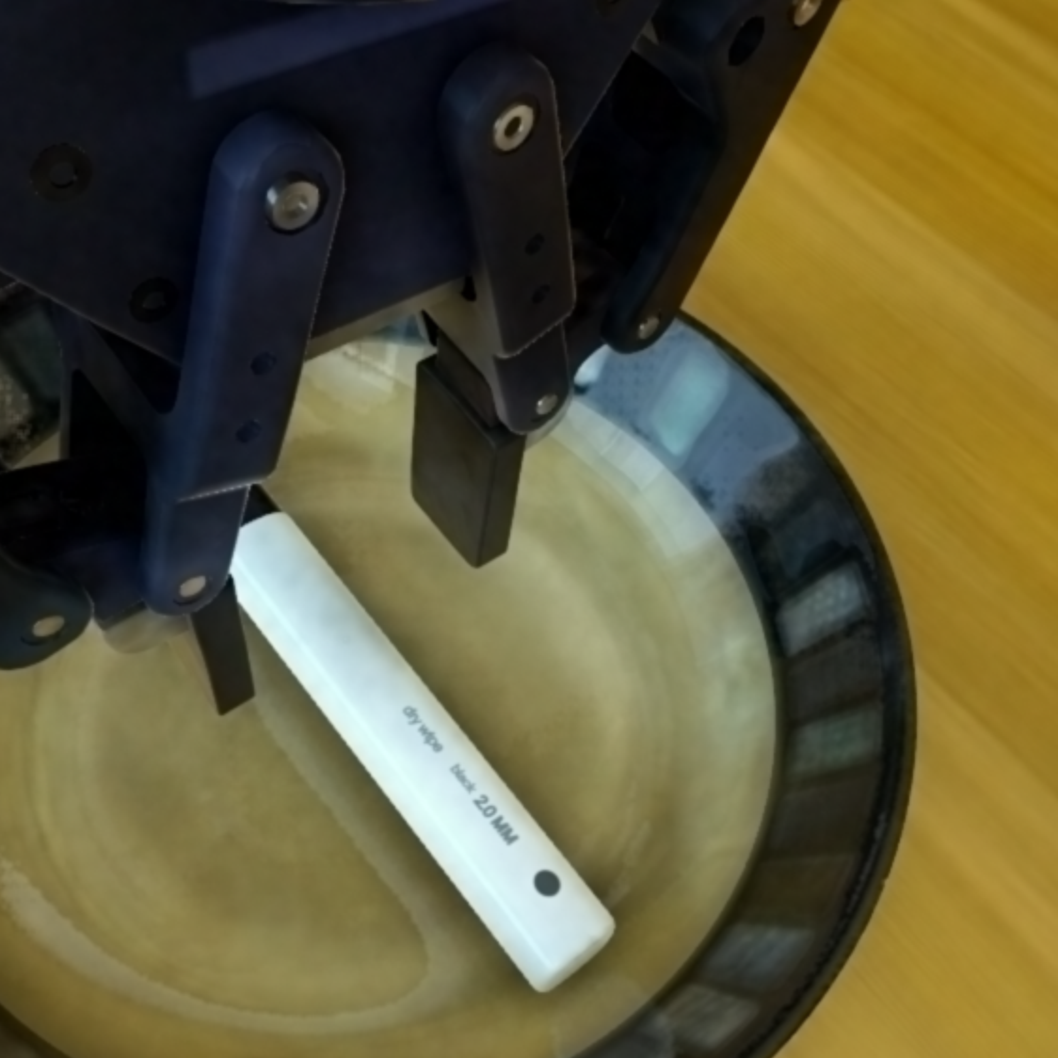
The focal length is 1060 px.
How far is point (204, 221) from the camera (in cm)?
9.9
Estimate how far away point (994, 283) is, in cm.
34.6
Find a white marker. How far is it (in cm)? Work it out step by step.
Pixel: (273, 563)
Opposite edges: (374, 777), (449, 716)
Apparent span = sqrt((449 - 374)^2 + (777 - 716)^2) = 97 px
Real span: about 1.8 cm
Distance from the camera = focal length * real span / apparent span = 1060 * 1.8 / 97 = 19.7 cm
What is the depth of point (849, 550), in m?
0.203
